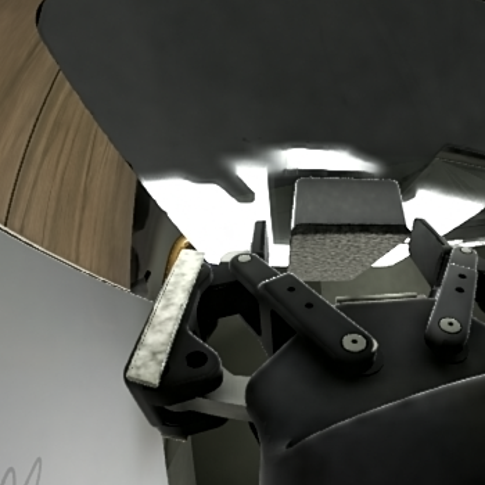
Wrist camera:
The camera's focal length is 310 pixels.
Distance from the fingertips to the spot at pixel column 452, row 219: 3.4 inches.
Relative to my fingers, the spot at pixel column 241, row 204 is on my left.
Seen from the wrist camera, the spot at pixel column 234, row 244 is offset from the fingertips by 2.8 inches left.
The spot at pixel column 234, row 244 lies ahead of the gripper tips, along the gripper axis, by 2.7 inches.
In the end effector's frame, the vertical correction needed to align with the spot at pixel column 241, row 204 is 0.4 inches up.
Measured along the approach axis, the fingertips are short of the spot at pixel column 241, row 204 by 0.2 inches.
